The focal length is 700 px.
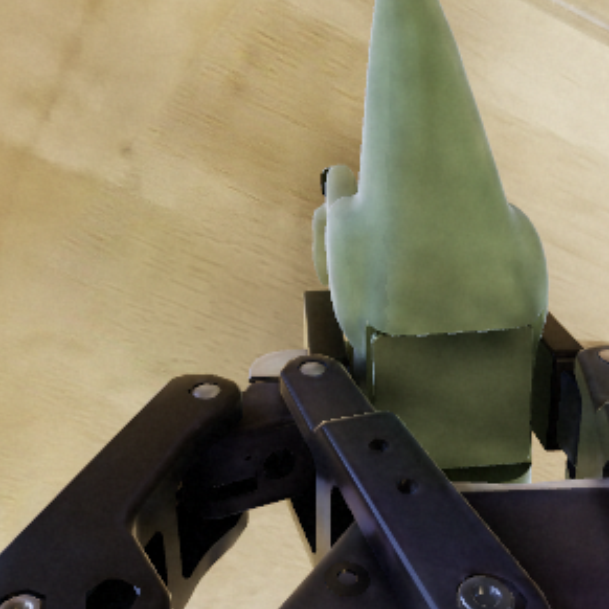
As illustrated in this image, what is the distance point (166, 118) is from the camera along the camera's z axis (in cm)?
18.3

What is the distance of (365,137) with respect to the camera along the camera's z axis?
0.452ft

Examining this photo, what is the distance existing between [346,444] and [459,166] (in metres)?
0.058

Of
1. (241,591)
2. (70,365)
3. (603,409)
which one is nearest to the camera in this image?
(603,409)

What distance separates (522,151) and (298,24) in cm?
7.1

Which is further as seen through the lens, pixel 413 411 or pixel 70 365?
pixel 70 365

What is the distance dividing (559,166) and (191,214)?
104mm

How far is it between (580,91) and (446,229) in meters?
0.090

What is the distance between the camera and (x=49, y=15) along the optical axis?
172 millimetres

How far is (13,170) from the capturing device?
0.612 ft

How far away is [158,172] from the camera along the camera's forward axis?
0.189 meters

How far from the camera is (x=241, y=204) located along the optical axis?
0.193 meters

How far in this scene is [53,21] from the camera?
0.566 feet

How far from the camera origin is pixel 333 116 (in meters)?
0.186

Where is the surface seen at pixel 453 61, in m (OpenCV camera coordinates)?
(0.029, -0.048, 0.134)

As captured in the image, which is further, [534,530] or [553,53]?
[553,53]

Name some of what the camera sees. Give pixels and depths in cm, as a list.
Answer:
- green dinosaur toy (430, 250): 12.5 cm

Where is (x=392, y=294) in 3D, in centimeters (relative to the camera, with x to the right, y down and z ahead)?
(1.6, -0.2, 12.6)
